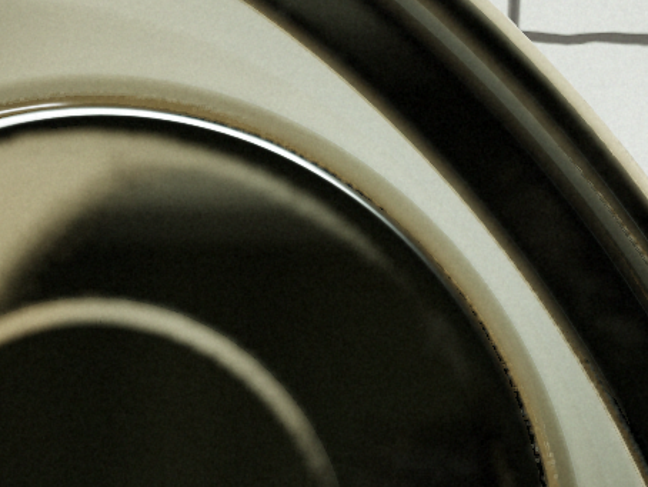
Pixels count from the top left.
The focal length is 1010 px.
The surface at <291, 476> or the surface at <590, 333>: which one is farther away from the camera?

surface at <291, 476>

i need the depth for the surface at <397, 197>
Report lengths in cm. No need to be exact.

20

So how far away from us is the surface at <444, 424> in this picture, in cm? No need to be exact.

20

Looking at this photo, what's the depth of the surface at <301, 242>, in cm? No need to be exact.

21

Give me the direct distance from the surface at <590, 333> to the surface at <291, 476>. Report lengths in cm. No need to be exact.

13

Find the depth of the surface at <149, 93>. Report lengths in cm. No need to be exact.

21

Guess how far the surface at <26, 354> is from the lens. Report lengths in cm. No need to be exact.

21

